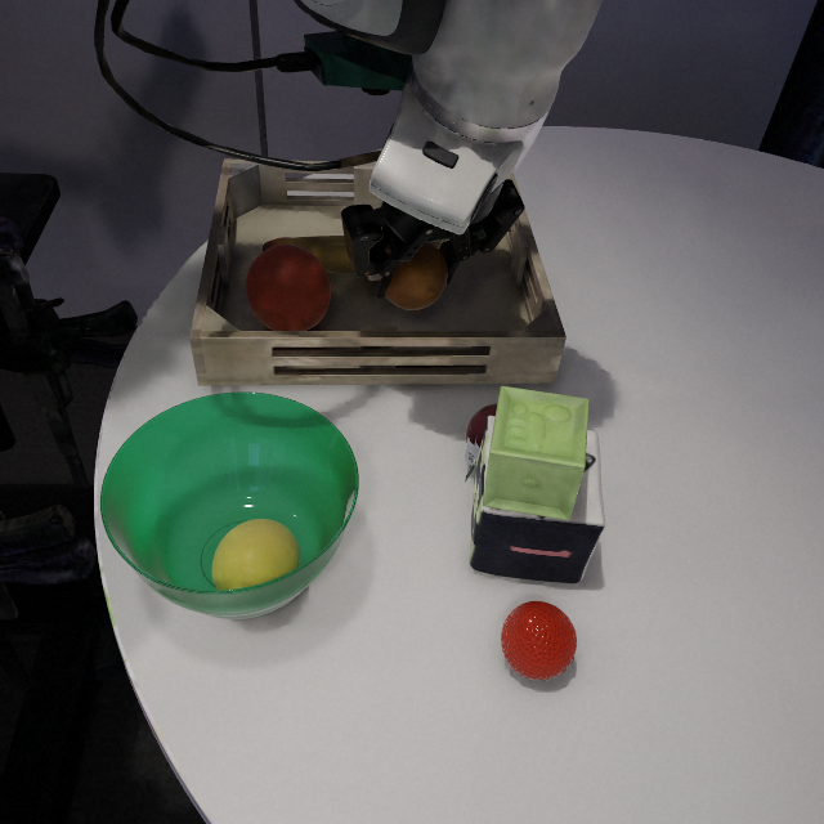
Input: What is the depth value of the light green toy block @ x=536, y=482? Use meters.
Output: 0.454 m
Input: What is the depth value of the green bowl? Use meters.
Output: 0.545 m
Input: What is the depth value of the red toy strawberry? Use meters.
Output: 0.453 m
Input: Can I get the width of the light green toy block @ x=536, y=482? Use meters.
Output: 0.054 m
